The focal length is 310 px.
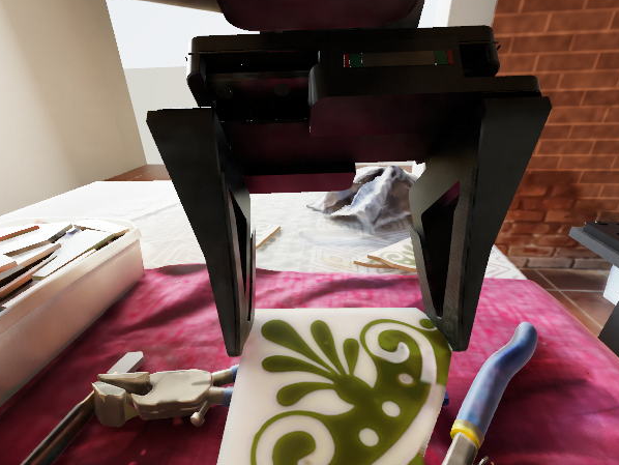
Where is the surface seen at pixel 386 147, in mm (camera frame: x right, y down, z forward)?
(31, -33, 134)

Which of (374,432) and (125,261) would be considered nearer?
(374,432)

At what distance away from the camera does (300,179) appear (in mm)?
147

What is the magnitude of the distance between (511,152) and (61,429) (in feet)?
0.776

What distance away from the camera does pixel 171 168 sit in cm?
9.4

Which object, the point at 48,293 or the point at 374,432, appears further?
the point at 48,293

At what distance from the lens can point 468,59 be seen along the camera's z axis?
11.0 cm

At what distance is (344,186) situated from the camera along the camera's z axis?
15.7 centimetres

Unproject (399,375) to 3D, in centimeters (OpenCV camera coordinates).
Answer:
(2.8, 4.7, 9.5)

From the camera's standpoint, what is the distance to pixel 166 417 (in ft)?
0.520

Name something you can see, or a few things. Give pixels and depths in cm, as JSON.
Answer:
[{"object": "blue handled running pliers", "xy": [194, 389], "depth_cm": 16.4}]

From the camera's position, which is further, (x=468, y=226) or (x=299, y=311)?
(x=299, y=311)

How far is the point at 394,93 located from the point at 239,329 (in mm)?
88

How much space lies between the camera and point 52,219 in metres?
0.325

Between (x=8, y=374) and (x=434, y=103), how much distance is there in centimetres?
26.0

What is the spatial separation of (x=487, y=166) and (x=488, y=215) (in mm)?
15

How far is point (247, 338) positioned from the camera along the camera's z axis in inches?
4.34

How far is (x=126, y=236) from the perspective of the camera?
27.4cm
